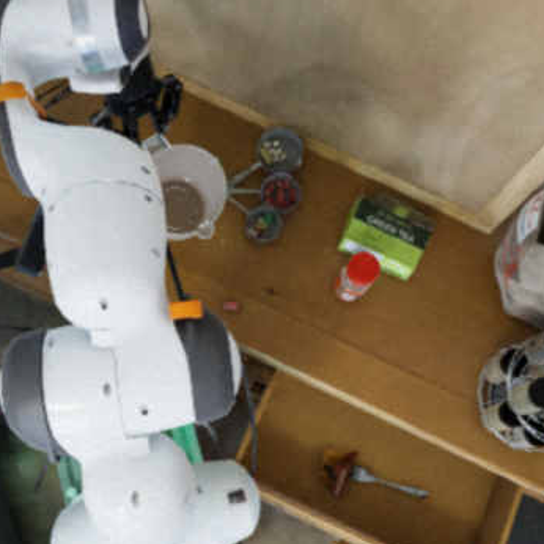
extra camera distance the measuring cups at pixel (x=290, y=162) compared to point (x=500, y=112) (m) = 0.3
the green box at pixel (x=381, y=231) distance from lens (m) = 1.3
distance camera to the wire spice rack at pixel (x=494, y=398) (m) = 1.3
